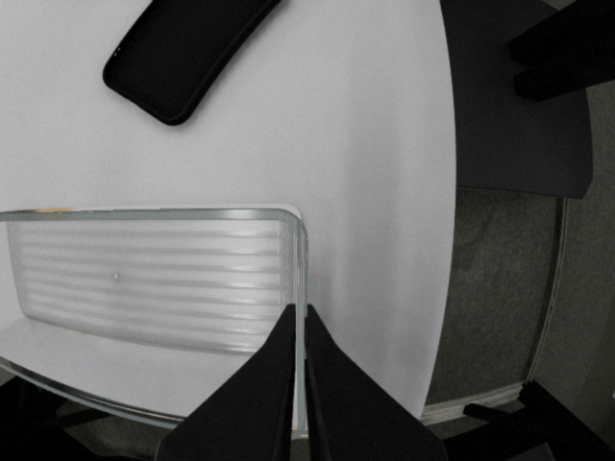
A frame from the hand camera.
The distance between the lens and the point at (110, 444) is 90 cm.
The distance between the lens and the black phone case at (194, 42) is 14 cm.
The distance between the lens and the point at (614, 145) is 78 cm.
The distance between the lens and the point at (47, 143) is 15 cm.
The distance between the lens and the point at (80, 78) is 14 cm.
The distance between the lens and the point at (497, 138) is 52 cm.
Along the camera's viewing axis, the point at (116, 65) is 14 cm out.
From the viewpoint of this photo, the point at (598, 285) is 87 cm away.
